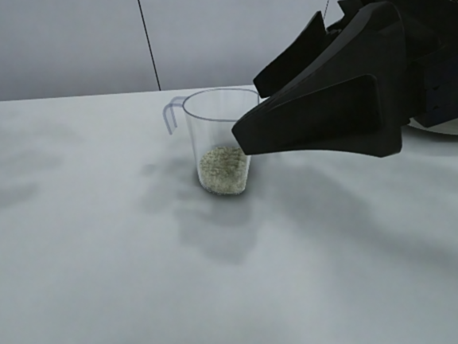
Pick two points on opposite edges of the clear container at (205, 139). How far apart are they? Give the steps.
Actual size ≈ 8.9 cm
Edge pixels: (199, 181), (213, 89)
Size in pixels = √((213 − 199)² + (181 − 89)²) = 93 px
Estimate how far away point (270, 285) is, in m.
0.119
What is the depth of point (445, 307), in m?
0.109
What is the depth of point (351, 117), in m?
0.086
